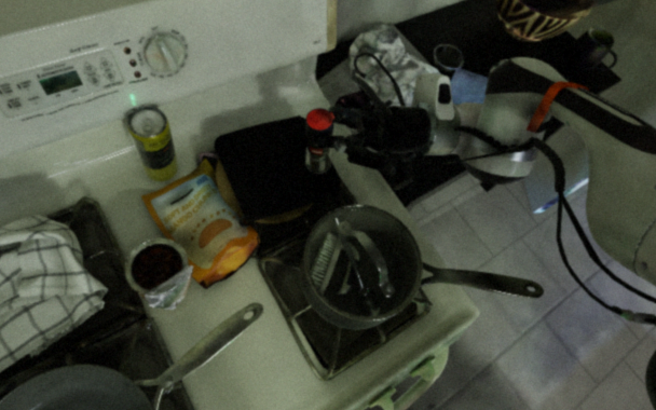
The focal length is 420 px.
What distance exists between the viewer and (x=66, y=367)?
0.506 m

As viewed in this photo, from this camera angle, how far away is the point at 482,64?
1.242 meters

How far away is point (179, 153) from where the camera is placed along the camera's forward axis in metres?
0.754

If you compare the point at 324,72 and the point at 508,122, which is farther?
the point at 324,72

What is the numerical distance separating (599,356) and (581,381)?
0.145 metres

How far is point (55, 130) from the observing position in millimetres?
568

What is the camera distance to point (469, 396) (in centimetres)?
153.5

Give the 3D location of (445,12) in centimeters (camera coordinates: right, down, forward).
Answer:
(37.2, -61.1, 132.0)

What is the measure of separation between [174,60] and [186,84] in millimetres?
62

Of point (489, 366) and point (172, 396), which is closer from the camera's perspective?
point (172, 396)

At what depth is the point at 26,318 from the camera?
1.797 feet

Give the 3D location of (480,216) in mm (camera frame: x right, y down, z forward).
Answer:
(692, 51, 1890)

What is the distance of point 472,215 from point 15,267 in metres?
1.703

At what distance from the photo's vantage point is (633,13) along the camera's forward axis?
4.746ft

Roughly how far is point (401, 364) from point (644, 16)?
1.506 meters

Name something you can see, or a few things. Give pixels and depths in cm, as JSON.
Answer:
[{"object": "frying pan", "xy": [85, 391], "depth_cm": 53.1}, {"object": "drink can", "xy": [164, 161], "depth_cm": 66.5}, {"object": "clear pot lid", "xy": [386, 275], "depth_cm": 55.4}, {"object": "black pot holder", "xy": [262, 176], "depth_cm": 69.7}, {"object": "dark mug", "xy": [601, 41], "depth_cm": 127.0}]

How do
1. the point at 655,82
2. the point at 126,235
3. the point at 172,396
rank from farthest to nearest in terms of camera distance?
1. the point at 655,82
2. the point at 126,235
3. the point at 172,396

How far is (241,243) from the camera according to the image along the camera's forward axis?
2.068 ft
